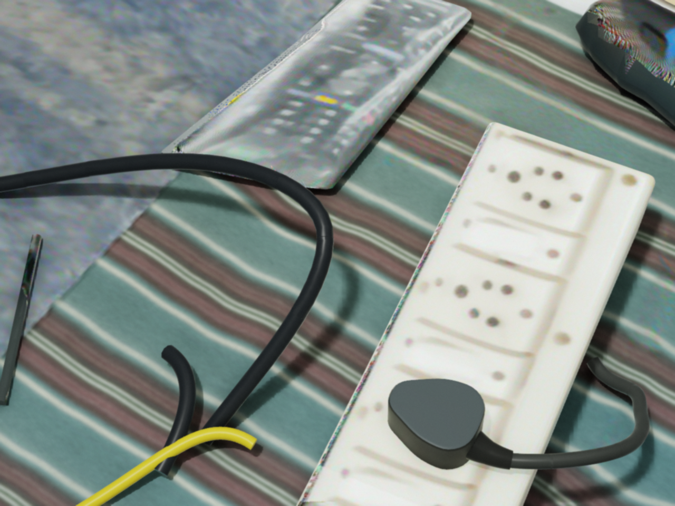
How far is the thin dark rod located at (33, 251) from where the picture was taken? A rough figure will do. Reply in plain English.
The depth is 76 cm.

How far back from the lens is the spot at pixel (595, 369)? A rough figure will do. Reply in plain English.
It's 71 cm away.

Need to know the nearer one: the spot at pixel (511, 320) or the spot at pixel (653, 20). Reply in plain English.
Pretty sure it's the spot at pixel (511, 320).

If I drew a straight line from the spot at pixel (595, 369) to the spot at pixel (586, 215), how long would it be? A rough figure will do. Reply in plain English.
Roughly 7 cm in a straight line.

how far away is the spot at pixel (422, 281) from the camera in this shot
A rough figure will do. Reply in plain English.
Its depth is about 69 cm.

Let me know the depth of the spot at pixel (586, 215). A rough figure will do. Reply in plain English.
It's 71 cm away.

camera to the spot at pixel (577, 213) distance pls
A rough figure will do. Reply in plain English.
71 cm, roughly.

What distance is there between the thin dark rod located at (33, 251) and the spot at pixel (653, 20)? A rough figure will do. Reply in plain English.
Straight line: 34 cm.

